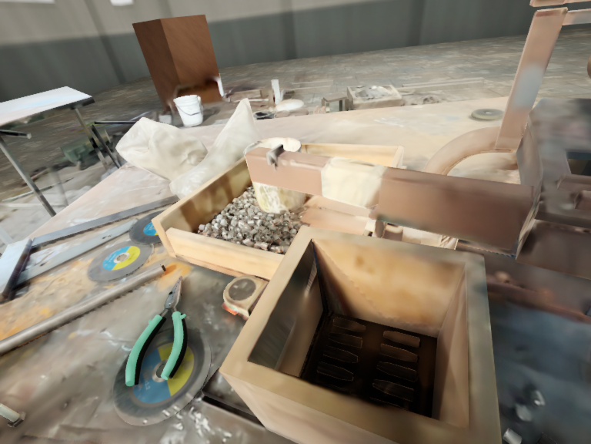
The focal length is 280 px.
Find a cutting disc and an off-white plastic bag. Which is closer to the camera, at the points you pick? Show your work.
Cutting disc: at (153, 407), depth ≈ 26.9 cm
Off-white plastic bag: at (140, 149), depth ≈ 60.2 cm
Compare the depths: 26.9 < 60.2
Closer to the camera: cutting disc
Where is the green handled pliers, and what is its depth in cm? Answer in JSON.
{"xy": [137, 351], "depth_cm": 30.5}
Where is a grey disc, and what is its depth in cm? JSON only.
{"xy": [495, 112], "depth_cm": 79.7}
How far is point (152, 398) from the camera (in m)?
0.276
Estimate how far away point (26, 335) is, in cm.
34.2
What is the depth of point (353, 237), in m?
0.245
